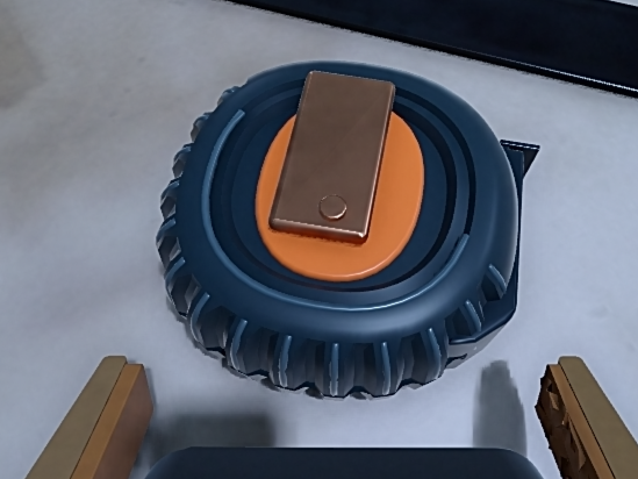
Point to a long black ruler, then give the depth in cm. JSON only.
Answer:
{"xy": [466, 26], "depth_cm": 16.8}

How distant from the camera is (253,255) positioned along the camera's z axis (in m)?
0.10

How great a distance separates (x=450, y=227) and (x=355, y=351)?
28 mm

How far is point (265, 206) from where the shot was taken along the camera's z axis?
0.11 metres

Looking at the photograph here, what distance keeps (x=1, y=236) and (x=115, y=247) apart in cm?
2.9

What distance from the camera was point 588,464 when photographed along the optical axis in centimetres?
8.5

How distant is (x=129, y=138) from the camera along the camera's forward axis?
159 millimetres

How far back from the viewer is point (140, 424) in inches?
4.10

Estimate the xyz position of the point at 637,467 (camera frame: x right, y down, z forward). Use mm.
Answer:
(46, 33, 82)

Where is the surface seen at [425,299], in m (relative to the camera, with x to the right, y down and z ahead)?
(0.018, 0.010, 0.098)

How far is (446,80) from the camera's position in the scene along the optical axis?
16.4 cm

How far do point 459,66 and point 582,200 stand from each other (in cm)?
5.2

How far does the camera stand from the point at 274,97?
0.391 ft

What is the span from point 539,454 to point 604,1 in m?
0.13

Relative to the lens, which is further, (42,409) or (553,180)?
(553,180)

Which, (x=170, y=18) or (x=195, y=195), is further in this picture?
(x=170, y=18)

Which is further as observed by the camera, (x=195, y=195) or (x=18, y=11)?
(x=18, y=11)

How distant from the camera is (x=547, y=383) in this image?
101 millimetres
